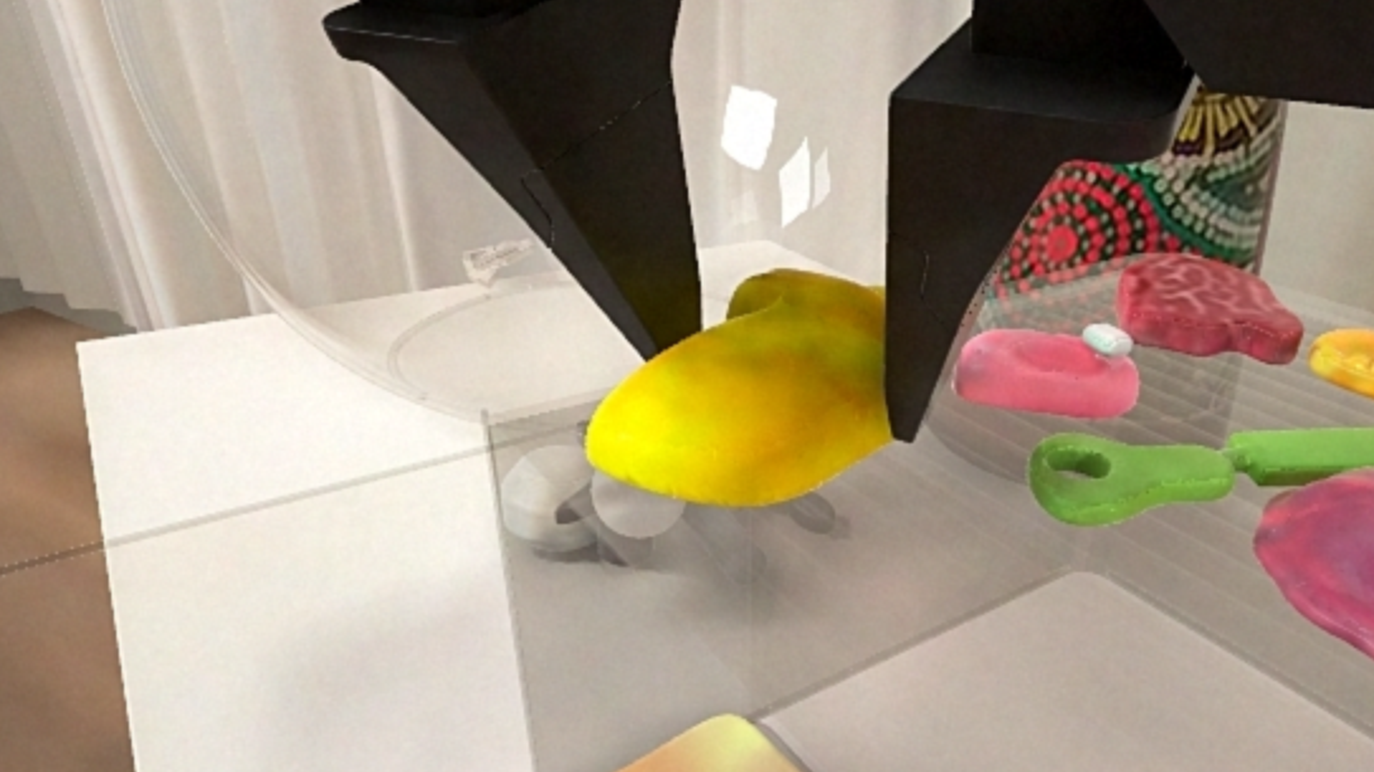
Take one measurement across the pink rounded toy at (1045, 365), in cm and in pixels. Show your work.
Real span ≈ 1.8 cm
Edge pixels: (1045, 334), (1045, 412)
Span in the image = 412 − 334 = 78 px
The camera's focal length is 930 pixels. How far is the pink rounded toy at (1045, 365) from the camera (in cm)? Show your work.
Distance = focal length × real span ÷ span in the image = 930 × 1.8 ÷ 78 = 21.5 cm
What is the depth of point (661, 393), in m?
0.149
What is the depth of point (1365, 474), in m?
0.161
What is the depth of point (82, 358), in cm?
52.0
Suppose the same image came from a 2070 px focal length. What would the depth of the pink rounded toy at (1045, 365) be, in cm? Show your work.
Distance = focal length × real span ÷ span in the image = 2070 × 1.8 ÷ 78 = 47.8 cm
